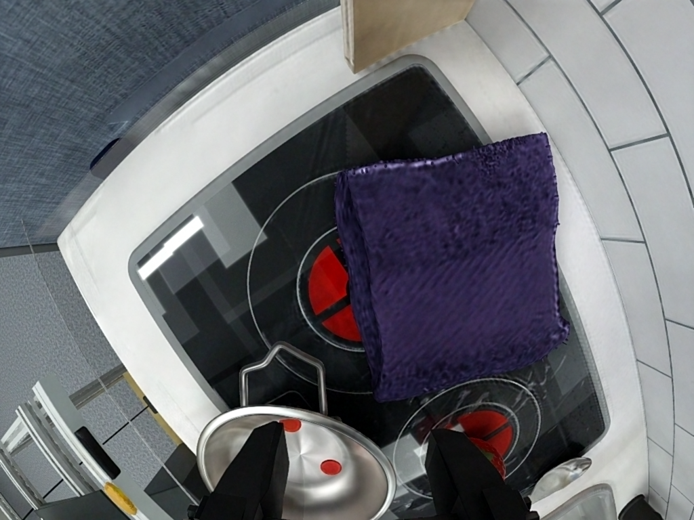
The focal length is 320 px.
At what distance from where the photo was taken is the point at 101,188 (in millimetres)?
147

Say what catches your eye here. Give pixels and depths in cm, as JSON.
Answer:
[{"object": "purple cloth", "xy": [453, 314], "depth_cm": 13.2}]

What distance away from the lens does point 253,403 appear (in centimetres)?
15.2

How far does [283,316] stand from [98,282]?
0.12 meters

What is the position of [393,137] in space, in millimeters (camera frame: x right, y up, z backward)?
(21, 56, -139)

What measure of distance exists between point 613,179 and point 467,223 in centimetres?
8.1

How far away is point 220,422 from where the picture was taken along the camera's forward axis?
123mm

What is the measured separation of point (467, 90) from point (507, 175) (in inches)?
2.03

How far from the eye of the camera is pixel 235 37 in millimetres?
209

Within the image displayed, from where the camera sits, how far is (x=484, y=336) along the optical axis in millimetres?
132

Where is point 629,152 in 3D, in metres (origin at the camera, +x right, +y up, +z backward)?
(0.119, 0.046, -0.094)

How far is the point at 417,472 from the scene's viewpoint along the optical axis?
156 millimetres

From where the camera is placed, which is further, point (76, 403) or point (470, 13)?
point (76, 403)

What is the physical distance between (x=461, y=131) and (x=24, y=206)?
34.4 cm

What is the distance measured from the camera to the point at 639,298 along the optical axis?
13.0cm

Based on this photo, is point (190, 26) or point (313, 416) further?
point (190, 26)

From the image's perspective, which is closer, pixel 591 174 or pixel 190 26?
pixel 591 174

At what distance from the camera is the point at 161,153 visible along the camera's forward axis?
0.475 feet
